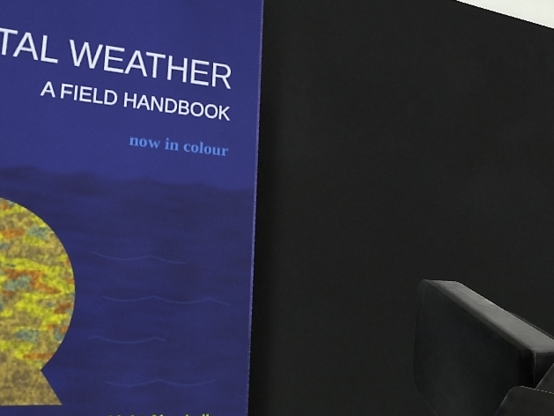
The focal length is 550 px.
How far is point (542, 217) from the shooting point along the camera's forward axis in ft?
1.16

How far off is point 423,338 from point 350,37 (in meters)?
0.25

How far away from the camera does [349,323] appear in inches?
11.58

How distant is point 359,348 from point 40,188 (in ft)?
0.59

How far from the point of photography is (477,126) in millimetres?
345

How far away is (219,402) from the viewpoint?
22.4 cm

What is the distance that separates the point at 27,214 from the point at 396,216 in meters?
0.20

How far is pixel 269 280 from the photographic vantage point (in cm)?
28.0

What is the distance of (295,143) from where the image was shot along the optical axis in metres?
0.30

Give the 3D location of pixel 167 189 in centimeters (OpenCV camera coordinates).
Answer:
(-4.5, -0.8, 22.5)

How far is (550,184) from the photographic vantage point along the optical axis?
1.183 ft

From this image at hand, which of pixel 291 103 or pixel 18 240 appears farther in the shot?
pixel 291 103

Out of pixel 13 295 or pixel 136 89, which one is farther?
pixel 136 89

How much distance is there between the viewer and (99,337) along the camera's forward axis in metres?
0.21

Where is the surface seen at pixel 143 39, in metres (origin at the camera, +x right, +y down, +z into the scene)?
(-0.057, -0.072, 0.227)

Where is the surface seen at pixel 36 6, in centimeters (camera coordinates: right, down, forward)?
(-9.8, -8.2, 21.2)

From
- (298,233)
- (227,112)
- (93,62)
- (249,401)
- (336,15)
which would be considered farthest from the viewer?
(336,15)

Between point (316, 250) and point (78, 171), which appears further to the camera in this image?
point (316, 250)

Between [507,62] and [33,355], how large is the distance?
32.2 centimetres

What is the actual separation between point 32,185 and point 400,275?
19.8 cm

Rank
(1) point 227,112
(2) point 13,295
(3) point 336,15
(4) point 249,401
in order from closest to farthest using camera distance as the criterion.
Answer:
(2) point 13,295, (1) point 227,112, (4) point 249,401, (3) point 336,15

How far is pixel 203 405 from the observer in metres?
0.22

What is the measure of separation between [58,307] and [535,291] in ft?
0.90
